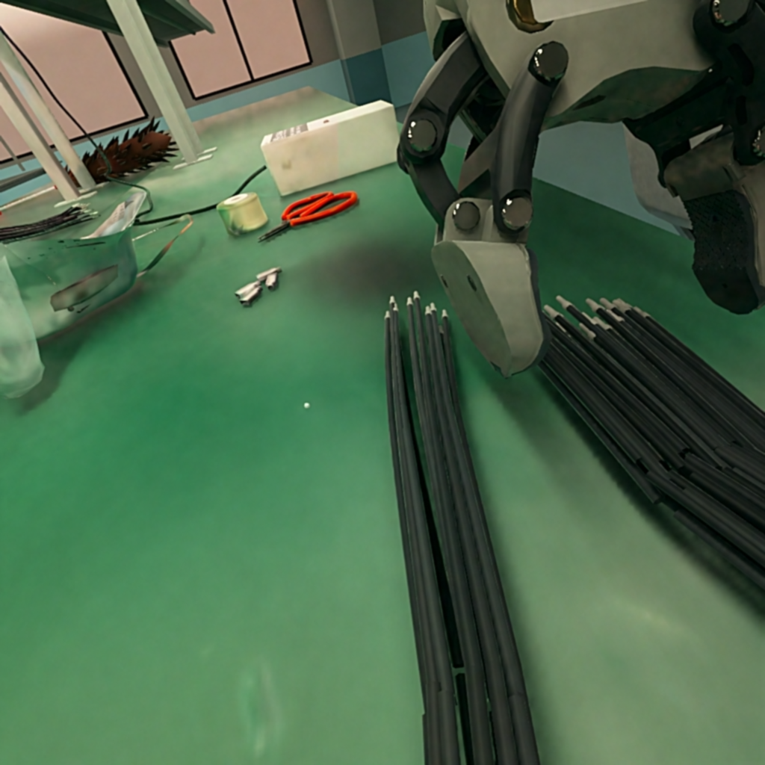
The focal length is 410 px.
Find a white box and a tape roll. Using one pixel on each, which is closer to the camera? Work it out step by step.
White box: pixel (314, 164), depth ≈ 52.5 cm
Tape roll: pixel (235, 213), depth ≈ 43.7 cm
Compare the depths: 43.7 < 52.5
Closer to the camera: tape roll
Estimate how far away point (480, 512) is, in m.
0.10
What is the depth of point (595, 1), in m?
0.10
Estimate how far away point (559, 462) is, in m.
0.14
